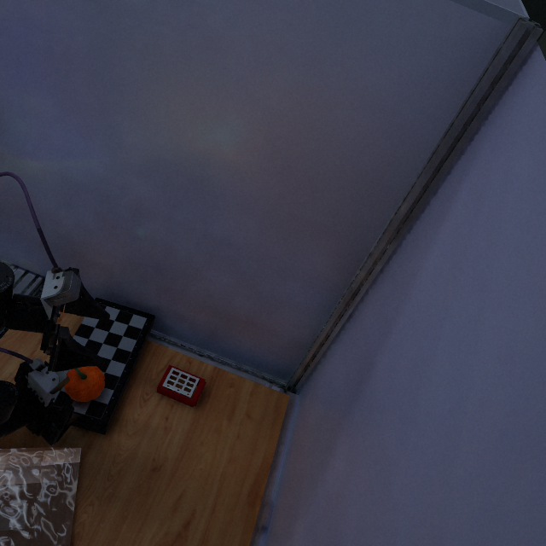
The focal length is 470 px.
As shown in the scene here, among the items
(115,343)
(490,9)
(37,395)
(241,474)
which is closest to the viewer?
(490,9)

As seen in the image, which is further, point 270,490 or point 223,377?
point 223,377

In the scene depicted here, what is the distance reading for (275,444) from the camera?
111.8cm

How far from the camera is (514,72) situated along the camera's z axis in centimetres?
60.1

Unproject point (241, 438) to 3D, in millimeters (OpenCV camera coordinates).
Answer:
(-76, 393, 1103)

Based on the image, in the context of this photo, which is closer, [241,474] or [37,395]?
[37,395]

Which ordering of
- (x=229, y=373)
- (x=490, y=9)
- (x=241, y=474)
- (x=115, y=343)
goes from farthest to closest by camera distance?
(x=229, y=373) > (x=115, y=343) > (x=241, y=474) > (x=490, y=9)

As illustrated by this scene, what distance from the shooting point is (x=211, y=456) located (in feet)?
3.468

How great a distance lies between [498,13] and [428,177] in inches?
9.46

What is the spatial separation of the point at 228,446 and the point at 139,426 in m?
0.208

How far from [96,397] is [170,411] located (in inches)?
6.67

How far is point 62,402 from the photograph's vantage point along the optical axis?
1007 millimetres

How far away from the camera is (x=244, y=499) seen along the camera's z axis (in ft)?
3.338

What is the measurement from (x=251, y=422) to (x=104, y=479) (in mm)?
347

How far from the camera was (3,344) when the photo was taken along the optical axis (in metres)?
1.094

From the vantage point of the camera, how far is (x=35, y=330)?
0.735 meters

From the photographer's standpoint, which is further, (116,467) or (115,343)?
(115,343)

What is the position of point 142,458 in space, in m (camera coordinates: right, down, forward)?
(-0.285, 0.404, 1.014)

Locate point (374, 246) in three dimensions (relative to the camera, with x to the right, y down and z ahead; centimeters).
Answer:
(19.1, -5.0, 87.5)

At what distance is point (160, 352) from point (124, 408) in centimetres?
16.8

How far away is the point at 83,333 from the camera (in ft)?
3.688

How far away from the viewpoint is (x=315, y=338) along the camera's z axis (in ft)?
3.670

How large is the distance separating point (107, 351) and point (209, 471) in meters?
0.368
